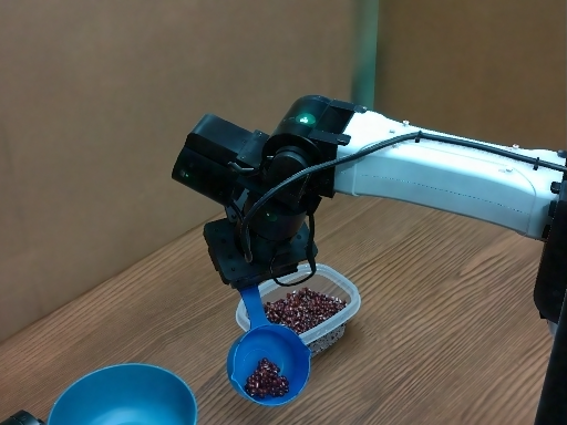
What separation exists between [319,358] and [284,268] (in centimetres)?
34.8

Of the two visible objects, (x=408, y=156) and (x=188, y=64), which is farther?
(x=188, y=64)

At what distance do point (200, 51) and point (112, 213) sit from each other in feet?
0.88

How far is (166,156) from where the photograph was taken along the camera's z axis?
1373mm

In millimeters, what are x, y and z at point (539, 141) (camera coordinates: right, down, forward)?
(412, -115, 1484)

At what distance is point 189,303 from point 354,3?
0.59 meters

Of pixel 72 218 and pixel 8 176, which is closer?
pixel 8 176

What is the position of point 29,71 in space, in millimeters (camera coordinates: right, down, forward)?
(-313, -174, 1136)

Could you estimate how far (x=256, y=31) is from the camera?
140.3 centimetres

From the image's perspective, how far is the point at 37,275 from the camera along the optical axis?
128.3cm

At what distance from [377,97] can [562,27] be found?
0.42 metres

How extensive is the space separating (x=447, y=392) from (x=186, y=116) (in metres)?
0.55

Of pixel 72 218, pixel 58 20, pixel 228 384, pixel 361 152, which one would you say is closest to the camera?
pixel 361 152

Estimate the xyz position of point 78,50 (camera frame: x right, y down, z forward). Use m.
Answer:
(-0.262, -0.207, 1.176)

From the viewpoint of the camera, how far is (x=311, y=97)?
0.80 metres

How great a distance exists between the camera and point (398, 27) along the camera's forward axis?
62.60 inches

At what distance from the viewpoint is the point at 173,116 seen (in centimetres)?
134.9

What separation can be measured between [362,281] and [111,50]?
19.40 inches

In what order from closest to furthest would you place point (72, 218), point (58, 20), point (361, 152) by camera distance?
point (361, 152) → point (58, 20) → point (72, 218)

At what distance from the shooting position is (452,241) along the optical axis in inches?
56.76

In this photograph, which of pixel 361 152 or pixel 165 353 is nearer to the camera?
pixel 361 152

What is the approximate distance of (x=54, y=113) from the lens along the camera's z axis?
119.1 centimetres

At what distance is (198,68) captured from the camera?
4.416ft
